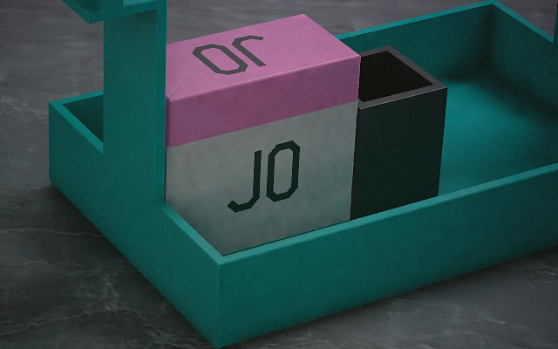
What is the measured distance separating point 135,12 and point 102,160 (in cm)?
6.7

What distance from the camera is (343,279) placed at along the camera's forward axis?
1.906 ft

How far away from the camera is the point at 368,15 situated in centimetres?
75.1

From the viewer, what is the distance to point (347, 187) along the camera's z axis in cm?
61.5

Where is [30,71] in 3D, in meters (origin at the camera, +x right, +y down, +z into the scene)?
(-0.081, -0.033, 0.705)

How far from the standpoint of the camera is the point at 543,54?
0.681m

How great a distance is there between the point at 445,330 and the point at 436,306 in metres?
0.012

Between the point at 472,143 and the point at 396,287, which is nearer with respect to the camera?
the point at 396,287

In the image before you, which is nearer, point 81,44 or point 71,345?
point 71,345

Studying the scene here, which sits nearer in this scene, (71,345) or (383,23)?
(71,345)

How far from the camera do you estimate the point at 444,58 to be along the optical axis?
0.698 metres

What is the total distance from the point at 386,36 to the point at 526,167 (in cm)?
6.4

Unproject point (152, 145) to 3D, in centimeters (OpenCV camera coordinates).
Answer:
(-3.3, -0.8, 57.3)

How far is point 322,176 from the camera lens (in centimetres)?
60.8

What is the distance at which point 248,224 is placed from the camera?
0.601 m

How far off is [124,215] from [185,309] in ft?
0.120

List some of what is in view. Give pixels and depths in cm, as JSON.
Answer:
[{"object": "caddy", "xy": [469, 127], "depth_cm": 67.3}]

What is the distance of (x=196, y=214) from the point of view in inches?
23.22
